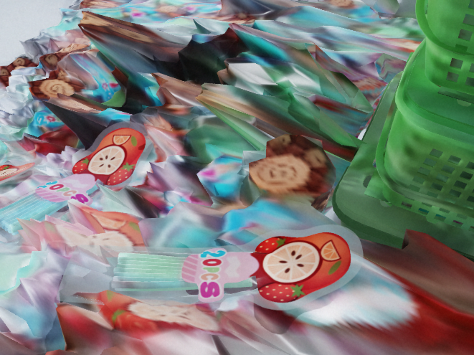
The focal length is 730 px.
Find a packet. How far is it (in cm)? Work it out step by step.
Location: (209, 272)
Edges: (58, 287), (362, 262)
Apparent span = sqrt((362 - 58)^2 + (287 - 262)^2) = 305 px
Real span: about 16.6 cm
Distance from the camera = focal length * real span / apparent span = 730 * 16.6 / 305 = 39.7 cm
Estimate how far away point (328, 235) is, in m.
0.41
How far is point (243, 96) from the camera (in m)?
0.52
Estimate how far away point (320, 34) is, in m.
0.73
